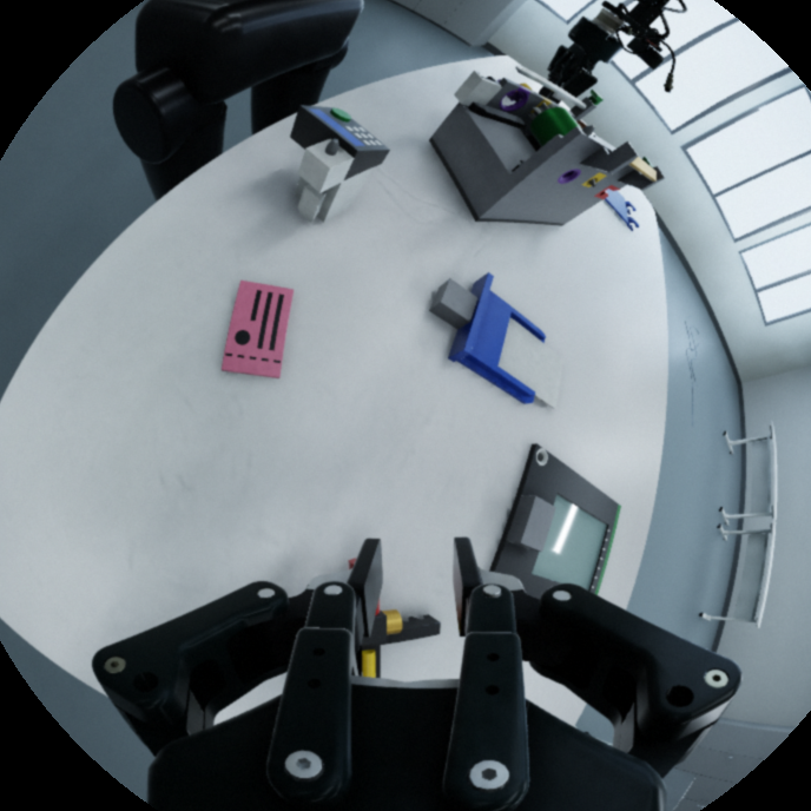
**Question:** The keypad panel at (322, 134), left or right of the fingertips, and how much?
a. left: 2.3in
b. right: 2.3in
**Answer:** a. left: 2.3in

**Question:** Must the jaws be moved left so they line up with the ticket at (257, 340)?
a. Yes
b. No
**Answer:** a. Yes

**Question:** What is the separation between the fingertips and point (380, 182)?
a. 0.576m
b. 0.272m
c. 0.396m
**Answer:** b. 0.272m

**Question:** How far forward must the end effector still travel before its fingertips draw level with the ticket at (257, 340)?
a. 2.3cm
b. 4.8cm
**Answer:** b. 4.8cm

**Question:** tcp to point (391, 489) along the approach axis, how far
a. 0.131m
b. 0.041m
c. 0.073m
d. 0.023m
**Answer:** c. 0.073m

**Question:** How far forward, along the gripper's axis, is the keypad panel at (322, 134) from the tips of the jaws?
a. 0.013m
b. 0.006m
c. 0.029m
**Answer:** c. 0.029m

